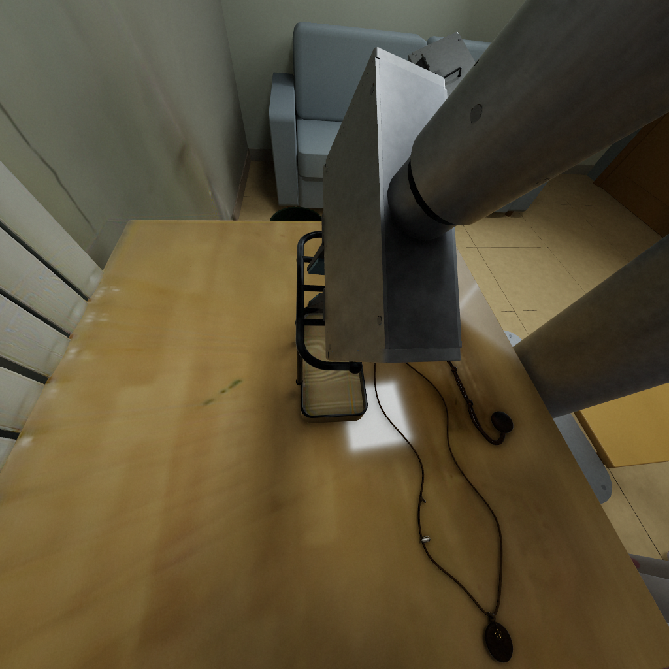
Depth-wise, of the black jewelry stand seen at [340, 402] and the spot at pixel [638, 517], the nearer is the black jewelry stand seen at [340, 402].
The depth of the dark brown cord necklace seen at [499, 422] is 0.39 m.
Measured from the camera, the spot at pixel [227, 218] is 1.58 m away.
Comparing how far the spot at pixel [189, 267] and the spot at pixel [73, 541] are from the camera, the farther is the spot at pixel [189, 267].
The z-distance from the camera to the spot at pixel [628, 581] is 0.31 m.
